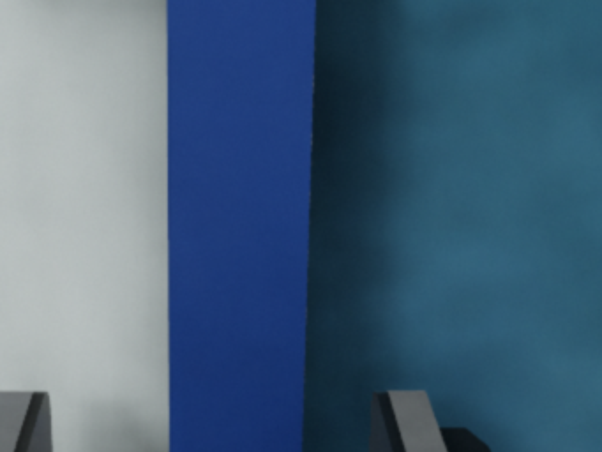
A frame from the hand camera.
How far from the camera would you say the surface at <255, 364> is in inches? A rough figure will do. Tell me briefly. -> Looks like 7 inches.
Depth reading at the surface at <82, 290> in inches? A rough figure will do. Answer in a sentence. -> The camera is 8 inches from the surface at <82, 290>.
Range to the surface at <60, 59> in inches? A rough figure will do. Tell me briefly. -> 7 inches.
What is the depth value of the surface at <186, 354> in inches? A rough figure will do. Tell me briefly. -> About 7 inches from the camera.
